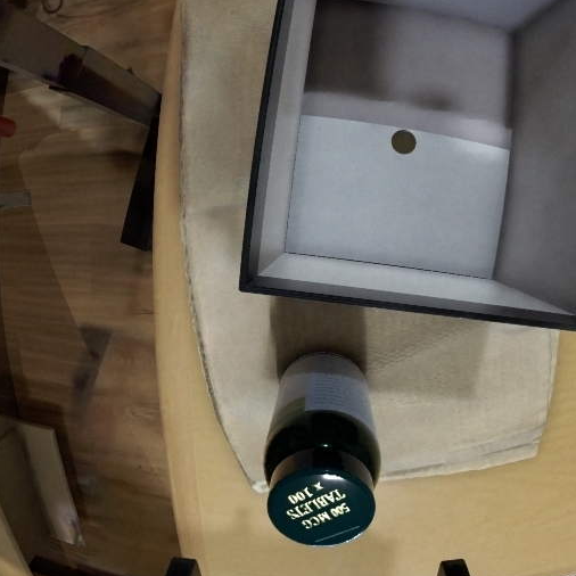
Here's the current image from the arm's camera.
The gripper's remaining advance to be level with the black box at (458,92) is 0.13 m.
The separation between the fingertips and the point at (358,409) measures 0.07 m.
To line the gripper up with the black box at (458,92) in its own frame, it must move 0.17 m up.
From the hand camera's perspective, the point at (472,32) is offset from the gripper centerline by 0.21 m up.
The gripper is lined up with the point at (353,281) once it moves 0.01 m right and 0.08 m up.
The approach-axis offset between the TCP and the point at (353,281) is 0.05 m.
To be in line with the black box at (458,92), the fingertips should slide 0.07 m right.
To reach the point at (472,32), the hand has to go right.
